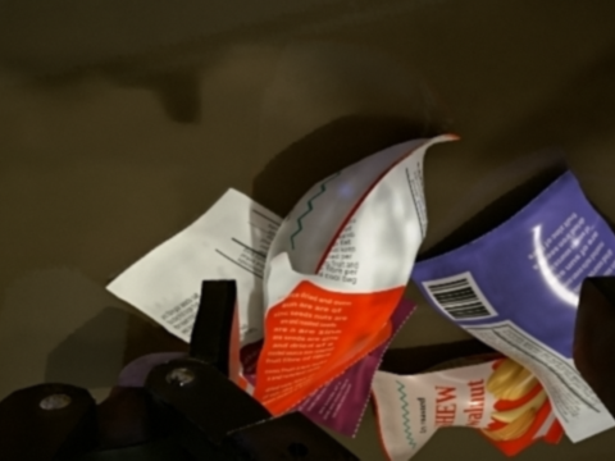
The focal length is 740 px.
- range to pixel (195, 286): 269 mm
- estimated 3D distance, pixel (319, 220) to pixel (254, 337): 83 mm
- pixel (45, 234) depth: 260 mm
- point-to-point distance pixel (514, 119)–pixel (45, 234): 163 mm
